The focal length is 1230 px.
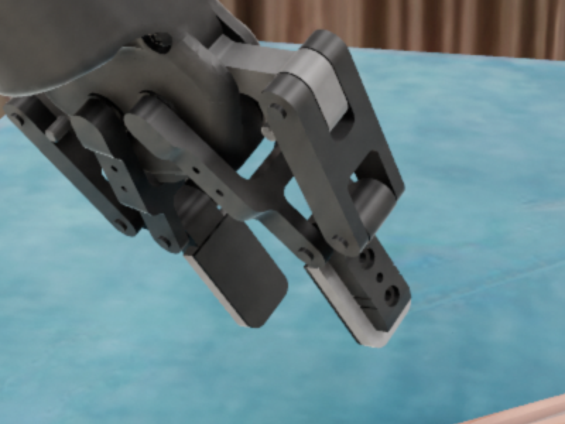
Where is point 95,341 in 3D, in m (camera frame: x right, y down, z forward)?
(-0.091, 0.063, 0.609)

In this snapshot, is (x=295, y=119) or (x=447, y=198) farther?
(x=447, y=198)

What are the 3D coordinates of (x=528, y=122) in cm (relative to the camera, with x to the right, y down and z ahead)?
(17.3, -6.3, 85.9)

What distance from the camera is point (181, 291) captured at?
651mm

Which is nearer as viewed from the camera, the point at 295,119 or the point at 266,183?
the point at 295,119

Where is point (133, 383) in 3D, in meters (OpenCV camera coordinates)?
(-0.068, 0.079, 0.574)

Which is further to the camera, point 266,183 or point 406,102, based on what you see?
point 406,102

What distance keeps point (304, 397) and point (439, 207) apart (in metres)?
0.215

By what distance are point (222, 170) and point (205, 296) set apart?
12.51 inches

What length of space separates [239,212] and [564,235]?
0.398 m

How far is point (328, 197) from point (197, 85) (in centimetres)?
4.4

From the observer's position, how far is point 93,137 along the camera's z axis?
1.159 ft

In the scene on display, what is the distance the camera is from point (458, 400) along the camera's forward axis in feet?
1.817

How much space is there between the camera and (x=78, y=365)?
0.590 meters

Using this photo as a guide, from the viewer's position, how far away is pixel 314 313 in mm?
628

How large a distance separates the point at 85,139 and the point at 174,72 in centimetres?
5.1

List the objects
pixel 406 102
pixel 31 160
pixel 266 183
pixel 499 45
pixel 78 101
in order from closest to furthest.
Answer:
pixel 266 183 < pixel 78 101 < pixel 31 160 < pixel 406 102 < pixel 499 45

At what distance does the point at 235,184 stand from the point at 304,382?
0.252 metres

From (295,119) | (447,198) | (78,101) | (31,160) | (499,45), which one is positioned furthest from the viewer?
(499,45)

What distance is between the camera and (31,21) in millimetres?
300

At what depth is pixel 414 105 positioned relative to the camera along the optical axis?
35.21 inches

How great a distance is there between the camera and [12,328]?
0.622 meters

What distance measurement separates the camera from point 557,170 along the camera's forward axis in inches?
30.82
